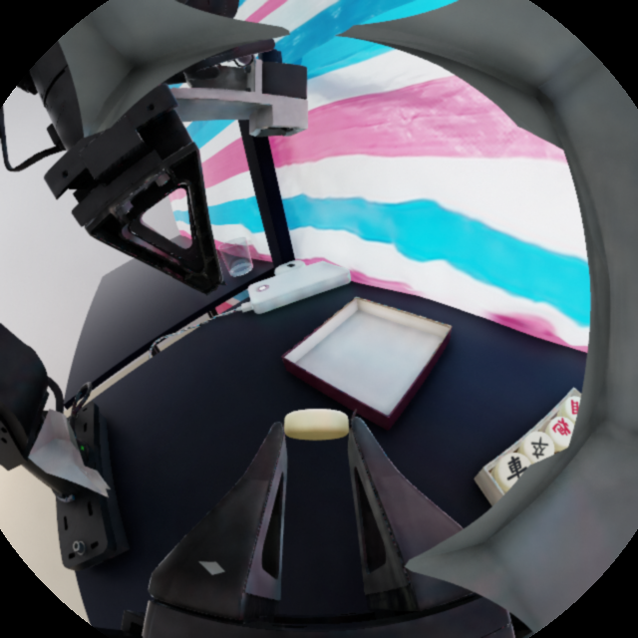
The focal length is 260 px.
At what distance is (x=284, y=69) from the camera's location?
0.102 metres

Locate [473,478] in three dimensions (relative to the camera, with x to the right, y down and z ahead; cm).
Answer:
(10.6, 11.0, 13.7)

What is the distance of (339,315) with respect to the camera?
301 mm

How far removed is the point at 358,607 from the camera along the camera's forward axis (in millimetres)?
84

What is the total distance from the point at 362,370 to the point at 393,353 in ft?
0.121

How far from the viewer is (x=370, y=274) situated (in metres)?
0.362

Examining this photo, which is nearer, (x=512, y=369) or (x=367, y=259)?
(x=512, y=369)

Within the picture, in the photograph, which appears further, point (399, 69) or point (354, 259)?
point (354, 259)

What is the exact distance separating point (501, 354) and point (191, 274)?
273 mm

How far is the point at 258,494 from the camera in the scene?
5.6 cm

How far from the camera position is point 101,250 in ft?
4.101

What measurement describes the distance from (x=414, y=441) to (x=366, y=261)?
247 millimetres

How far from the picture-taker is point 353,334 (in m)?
0.288

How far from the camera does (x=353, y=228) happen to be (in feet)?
1.094

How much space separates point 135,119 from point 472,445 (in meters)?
0.268

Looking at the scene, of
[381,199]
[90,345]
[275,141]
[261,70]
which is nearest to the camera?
[261,70]

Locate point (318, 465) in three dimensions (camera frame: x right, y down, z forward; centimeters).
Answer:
(0.0, 10.8, 17.5)

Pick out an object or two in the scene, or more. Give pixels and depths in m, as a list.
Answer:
- white power bank (283,285): 0.382 m
- box lid (353,365): 0.250 m
- clear cup (240,258): 0.503 m
